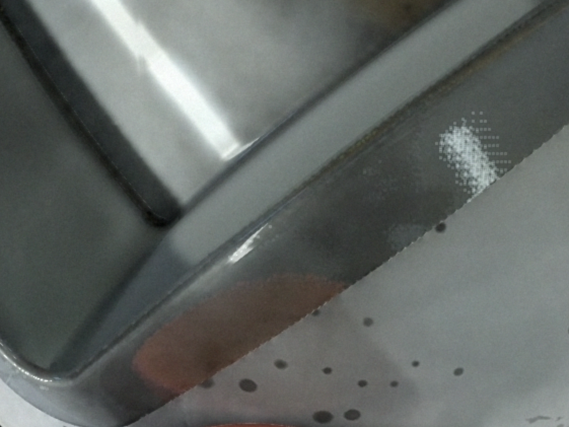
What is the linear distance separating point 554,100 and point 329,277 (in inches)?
1.54

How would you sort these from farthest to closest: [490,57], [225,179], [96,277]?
[225,179], [96,277], [490,57]

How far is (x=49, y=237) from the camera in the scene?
0.306 feet

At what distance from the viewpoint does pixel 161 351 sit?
6.0 cm

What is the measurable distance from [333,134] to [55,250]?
0.08 meters

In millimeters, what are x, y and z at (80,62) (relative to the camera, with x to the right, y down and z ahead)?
(-70, -51, 117)

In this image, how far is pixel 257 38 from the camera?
0.359ft

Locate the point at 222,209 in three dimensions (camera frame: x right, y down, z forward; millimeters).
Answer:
(-12, -1, 78)

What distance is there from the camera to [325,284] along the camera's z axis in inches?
2.13

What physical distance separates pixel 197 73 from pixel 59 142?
0.05 meters

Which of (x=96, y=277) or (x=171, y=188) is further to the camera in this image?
(x=171, y=188)

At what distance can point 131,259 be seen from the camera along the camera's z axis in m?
0.11

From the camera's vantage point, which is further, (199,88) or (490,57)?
(199,88)

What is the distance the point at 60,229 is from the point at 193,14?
73 millimetres

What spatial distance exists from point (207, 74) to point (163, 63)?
1.5cm

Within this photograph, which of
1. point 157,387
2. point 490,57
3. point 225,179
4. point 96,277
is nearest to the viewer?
point 490,57

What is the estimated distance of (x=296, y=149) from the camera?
0.07 metres

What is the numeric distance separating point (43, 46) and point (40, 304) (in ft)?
0.30

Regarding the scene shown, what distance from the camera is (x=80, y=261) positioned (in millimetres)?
98

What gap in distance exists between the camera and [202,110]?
11.8 cm

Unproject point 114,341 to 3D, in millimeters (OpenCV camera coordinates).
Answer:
(-29, 21, 61)

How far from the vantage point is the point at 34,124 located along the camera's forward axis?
108 mm

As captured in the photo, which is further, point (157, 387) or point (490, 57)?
point (157, 387)
